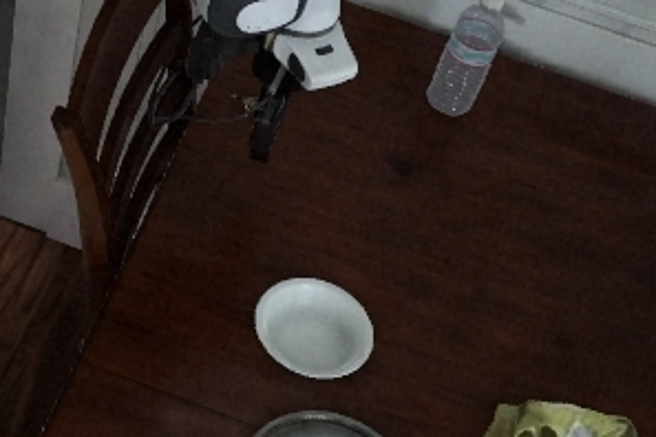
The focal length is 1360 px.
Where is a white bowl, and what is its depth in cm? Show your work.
Pixel: (288, 316)
Opposite edges: (256, 327), (373, 327)
Size in the image = 373 - 256 = 117 px
Actual size ≈ 13.6 cm
Distance from the camera = focal length * actual size / size in the image = 1360 * 13.6 / 117 = 158.1 cm
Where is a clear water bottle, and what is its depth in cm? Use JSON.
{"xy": [451, 96], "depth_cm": 183.4}
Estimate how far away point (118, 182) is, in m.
1.73
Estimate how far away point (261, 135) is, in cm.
155.8
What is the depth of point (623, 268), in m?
1.72
